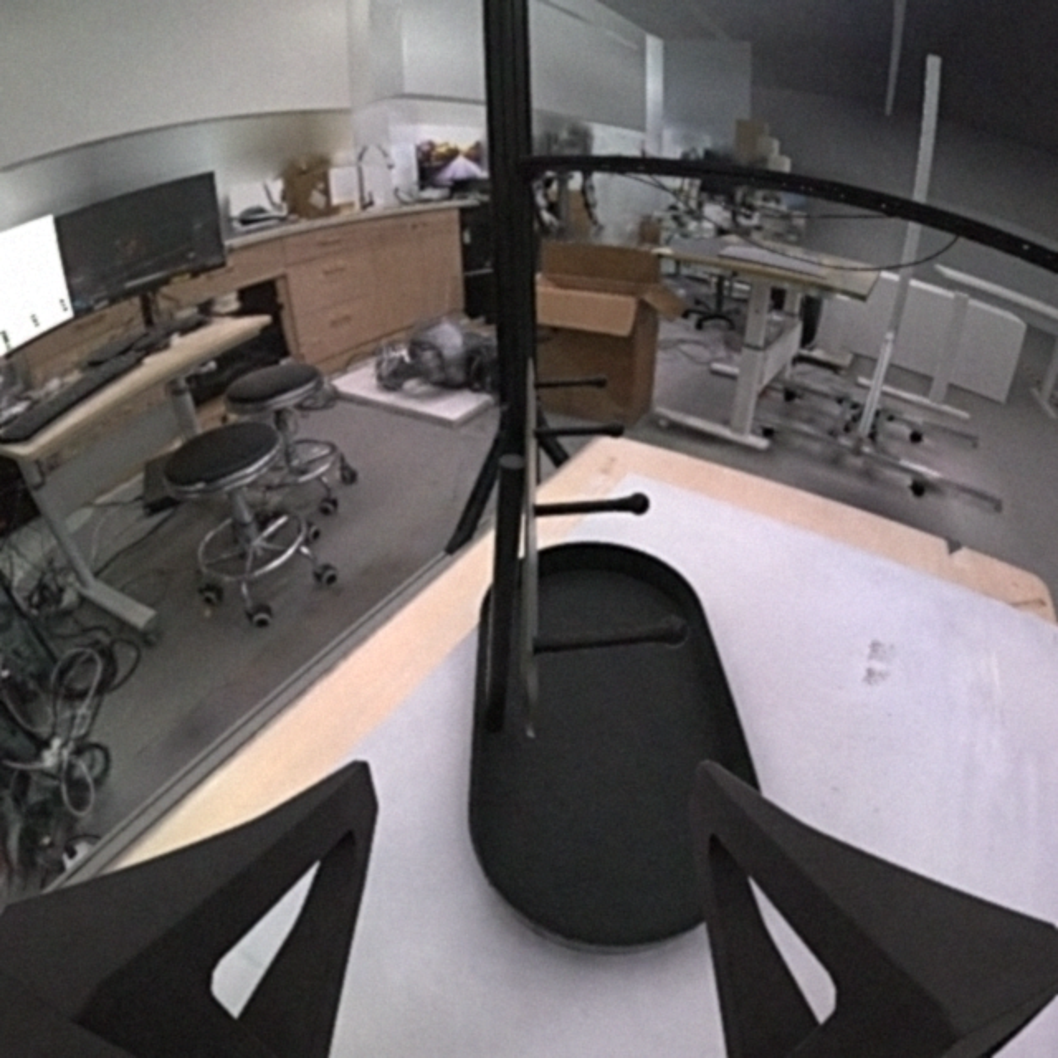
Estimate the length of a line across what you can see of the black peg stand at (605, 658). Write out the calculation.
Real span ≈ 16.6 cm
Edges: (476, 651), (723, 666)
Apparent span = √((723 − 476)² + (666 − 651)²) = 247 px
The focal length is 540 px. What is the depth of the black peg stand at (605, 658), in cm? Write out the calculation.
Depth = focal length × real span ÷ apparent span = 540 × 16.6 ÷ 247 = 36.3 cm
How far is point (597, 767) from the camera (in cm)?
29.7
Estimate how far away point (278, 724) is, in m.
0.349
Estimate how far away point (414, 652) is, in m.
0.408
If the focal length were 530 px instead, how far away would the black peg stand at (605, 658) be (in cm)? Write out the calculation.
Depth = focal length × real span ÷ apparent span = 530 × 16.6 ÷ 247 = 35.6 cm
